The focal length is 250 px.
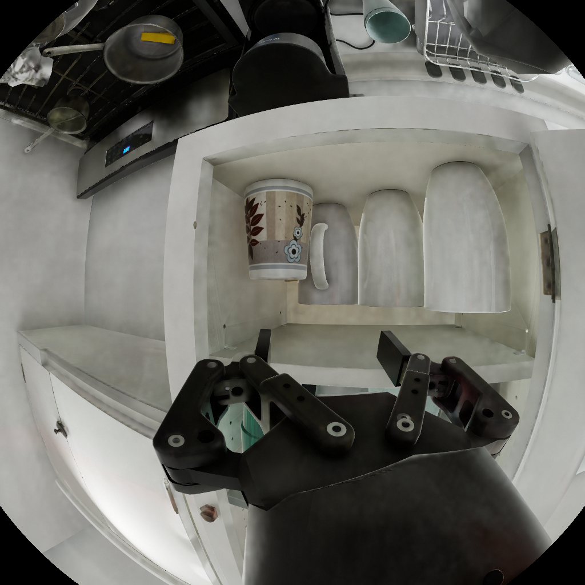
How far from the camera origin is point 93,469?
311 mm

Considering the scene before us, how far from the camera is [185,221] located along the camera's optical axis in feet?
0.68

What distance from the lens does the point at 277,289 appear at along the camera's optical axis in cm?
45.3

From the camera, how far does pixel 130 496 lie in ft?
0.88

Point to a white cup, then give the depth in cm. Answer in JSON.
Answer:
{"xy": [455, 247], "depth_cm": 18.1}

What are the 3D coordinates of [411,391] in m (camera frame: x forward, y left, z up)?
(0.082, -0.045, -0.037)

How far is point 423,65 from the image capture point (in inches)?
15.69

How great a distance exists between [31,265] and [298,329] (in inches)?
38.28

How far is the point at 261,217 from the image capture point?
26.8cm

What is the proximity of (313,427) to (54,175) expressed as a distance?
46.23 inches

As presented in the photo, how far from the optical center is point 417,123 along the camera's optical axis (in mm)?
149

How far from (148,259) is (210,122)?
0.43 meters

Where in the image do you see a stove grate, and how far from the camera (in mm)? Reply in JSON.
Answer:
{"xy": [127, 101], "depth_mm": 500}

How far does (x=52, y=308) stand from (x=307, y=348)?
3.265ft

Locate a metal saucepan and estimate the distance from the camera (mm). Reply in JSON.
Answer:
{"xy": [137, 59], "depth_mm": 337}

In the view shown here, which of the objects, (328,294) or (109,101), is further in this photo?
(109,101)

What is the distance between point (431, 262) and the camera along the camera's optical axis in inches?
8.18

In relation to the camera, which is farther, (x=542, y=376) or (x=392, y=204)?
(x=392, y=204)

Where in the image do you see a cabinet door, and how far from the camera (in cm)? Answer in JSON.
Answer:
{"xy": [42, 405], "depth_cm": 40.1}

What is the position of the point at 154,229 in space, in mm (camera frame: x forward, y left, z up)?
(649, 410, 186)

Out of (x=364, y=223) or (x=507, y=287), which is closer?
(x=507, y=287)
